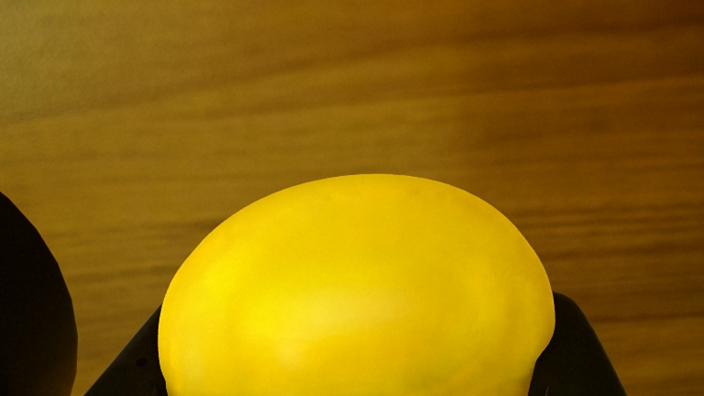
Prompt: Estimate the true distance between the spot at pixel x=146, y=170 and the spot at pixel x=132, y=293.
Response: About 1.6 in

Prompt: the depth at the spot at pixel x=132, y=293?
Response: About 7.6 in

Prompt: the depth at the spot at pixel x=533, y=348?
Response: About 3.7 in

